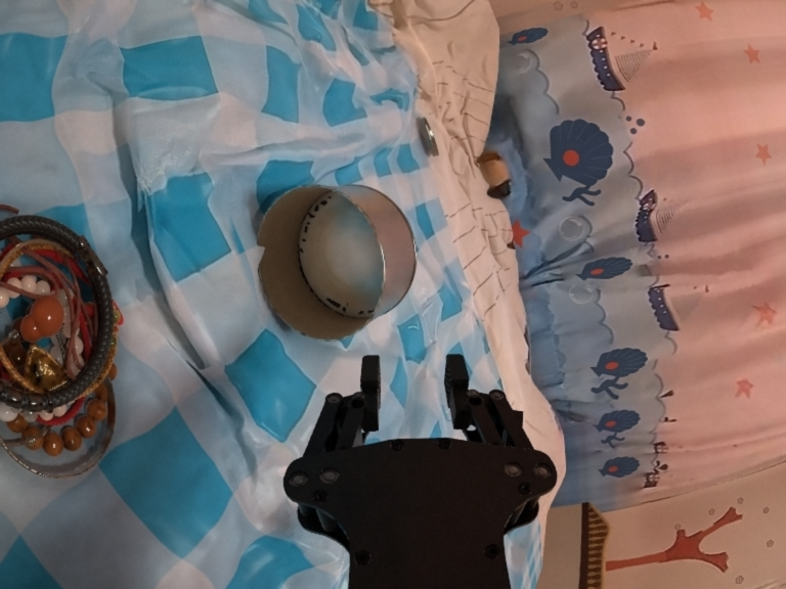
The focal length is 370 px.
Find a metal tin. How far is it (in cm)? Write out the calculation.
Location: (357, 251)
Endpoints: (259, 262), (416, 262)
Span in the image = 416 - 259 = 157 px
Actual span ≈ 11.1 cm
Distance from the camera = focal length * actual span / span in the image = 370 * 11.1 / 157 = 26.2 cm
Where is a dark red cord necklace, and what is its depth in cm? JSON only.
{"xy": [40, 326], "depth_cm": 8.9}
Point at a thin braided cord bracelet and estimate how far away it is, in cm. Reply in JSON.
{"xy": [38, 242], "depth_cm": 9.7}
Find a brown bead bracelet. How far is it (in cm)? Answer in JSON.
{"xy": [95, 413], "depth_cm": 11.8}
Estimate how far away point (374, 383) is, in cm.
15.3
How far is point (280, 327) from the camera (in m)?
0.249
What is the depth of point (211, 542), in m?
0.136
